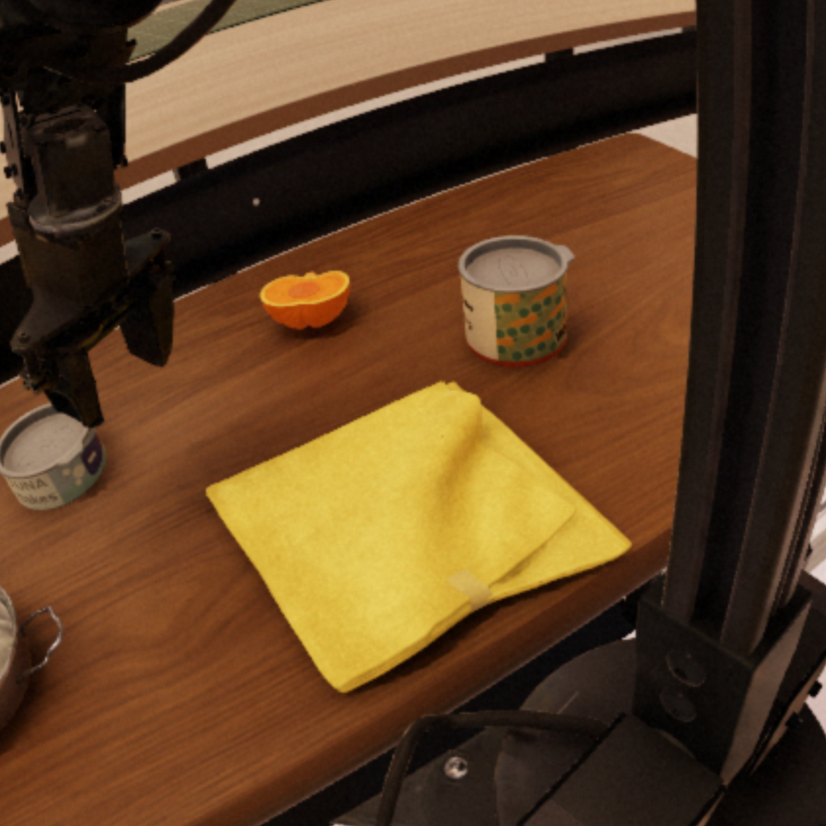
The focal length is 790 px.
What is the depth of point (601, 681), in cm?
22.7
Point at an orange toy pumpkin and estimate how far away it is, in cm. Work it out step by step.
Location: (310, 309)
Opposite edges: (262, 305), (349, 296)
Size in pixels = sqrt((349 - 262)^2 + (305 - 296)^2) = 87 px
Physical size ≈ 5.7 cm
Distance = focal length * physical size / size in pixels = 790 * 5.7 / 87 = 51.8 cm
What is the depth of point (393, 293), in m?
0.536
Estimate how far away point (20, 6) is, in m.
0.173
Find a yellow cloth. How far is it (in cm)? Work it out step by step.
Location: (483, 520)
Opposite edges: (270, 592), (541, 457)
Size in pixels = sqrt((541 - 270)^2 + (592 - 457)^2) = 303 px
Physical size ≈ 15.4 cm
Distance = focal length * physical size / size in pixels = 790 * 15.4 / 303 = 40.2 cm
